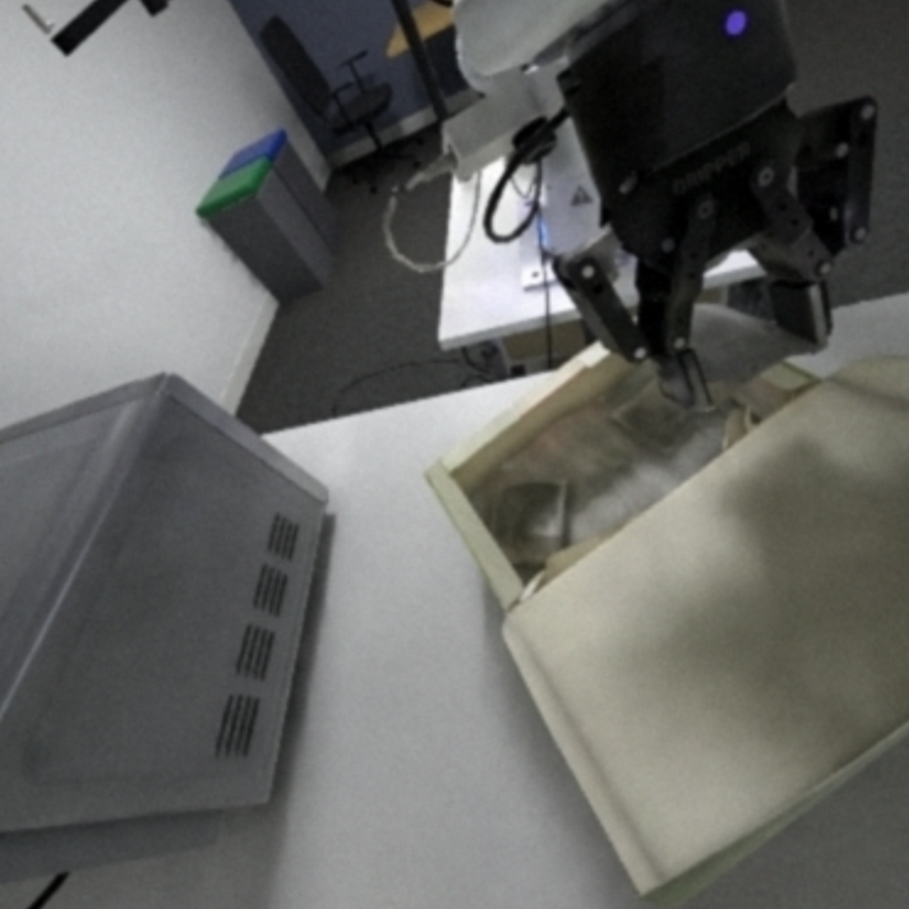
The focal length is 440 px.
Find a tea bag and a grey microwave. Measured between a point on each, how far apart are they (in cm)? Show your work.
Tea bag: at (731, 351), depth: about 23.2 cm
Grey microwave: at (13, 667), depth: about 24.1 cm
Difference across the image: about 42.1 cm
Depth difference = 24.1 - 23.2 = 0.9 cm
Total distance = sqrt(difference across the image^2 + depth difference^2) = sqrt(42.1^2 + 0.9^2) = 42.1 cm
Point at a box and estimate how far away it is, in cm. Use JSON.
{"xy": [777, 591], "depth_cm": 21.2}
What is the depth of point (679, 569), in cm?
24.3
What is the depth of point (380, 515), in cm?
50.9
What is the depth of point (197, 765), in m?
0.31
